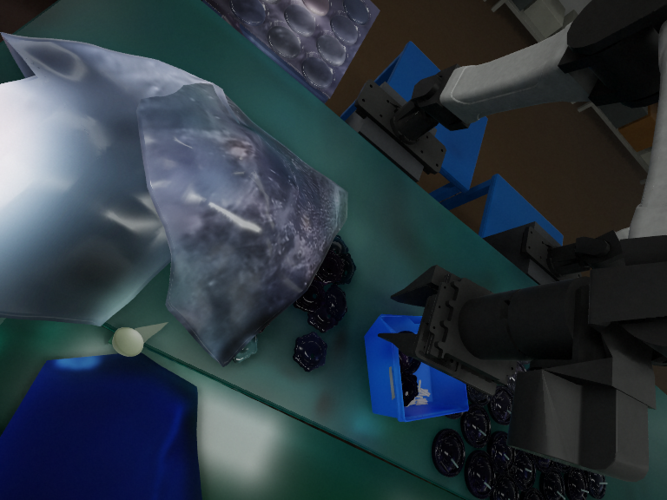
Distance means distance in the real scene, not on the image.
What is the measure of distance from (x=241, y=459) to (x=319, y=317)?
185mm

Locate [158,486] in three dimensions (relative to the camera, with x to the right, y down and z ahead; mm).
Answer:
(-170, 230, 359)

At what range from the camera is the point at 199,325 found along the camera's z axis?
384 mm

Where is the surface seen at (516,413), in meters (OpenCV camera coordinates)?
(0.119, 0.107, 0.240)

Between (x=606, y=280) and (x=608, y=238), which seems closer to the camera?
(x=606, y=280)

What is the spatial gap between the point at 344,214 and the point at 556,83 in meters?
0.285

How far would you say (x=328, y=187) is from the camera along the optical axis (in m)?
0.522

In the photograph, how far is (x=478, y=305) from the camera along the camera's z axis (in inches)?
12.48

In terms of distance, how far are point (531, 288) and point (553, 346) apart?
1.86 inches

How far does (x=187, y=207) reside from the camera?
0.355m

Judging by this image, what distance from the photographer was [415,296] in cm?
39.8

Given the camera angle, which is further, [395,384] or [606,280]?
[395,384]

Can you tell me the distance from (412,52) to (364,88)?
0.770 metres

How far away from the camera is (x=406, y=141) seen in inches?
25.36

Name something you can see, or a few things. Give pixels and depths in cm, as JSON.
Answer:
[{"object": "disc", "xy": [313, 73], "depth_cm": 65.0}, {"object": "plastic bag", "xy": [60, 116], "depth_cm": 33.8}]

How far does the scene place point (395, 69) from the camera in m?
1.190

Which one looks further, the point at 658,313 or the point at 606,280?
the point at 606,280

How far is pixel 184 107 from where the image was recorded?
39.9 centimetres
